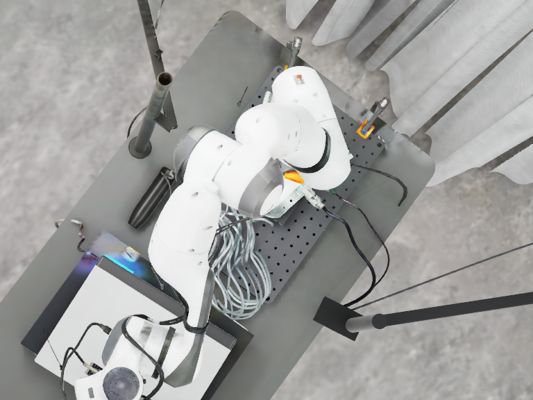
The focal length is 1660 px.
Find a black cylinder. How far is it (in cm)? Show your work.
Location: (139, 213)
Opposite edges: (132, 226), (171, 170)
Apparent span = √((171 − 132)² + (226 − 170)²) = 68 px
Real span ≈ 15.1 cm
Depth = focal length × real span ÷ apparent span = 1660 × 15.1 ÷ 68 = 368.6 cm
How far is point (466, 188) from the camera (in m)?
4.701
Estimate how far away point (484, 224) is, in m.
4.696
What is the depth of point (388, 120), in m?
4.694
